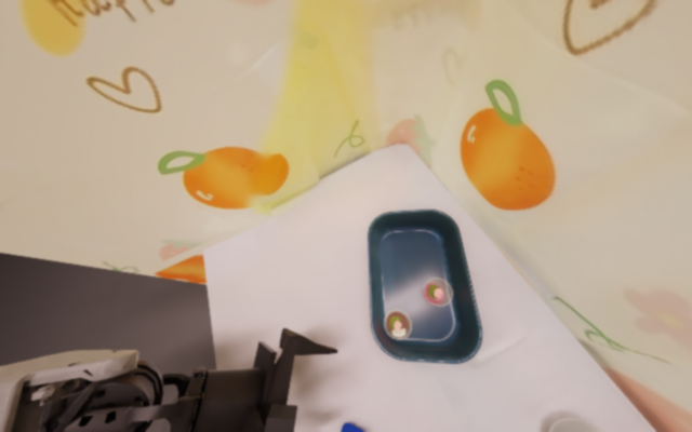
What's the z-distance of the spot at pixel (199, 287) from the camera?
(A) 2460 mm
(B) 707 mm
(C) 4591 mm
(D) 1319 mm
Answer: (D)
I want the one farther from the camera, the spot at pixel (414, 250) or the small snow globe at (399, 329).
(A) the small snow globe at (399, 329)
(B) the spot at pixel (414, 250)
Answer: (B)
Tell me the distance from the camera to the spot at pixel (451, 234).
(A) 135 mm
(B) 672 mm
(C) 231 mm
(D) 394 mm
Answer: (D)
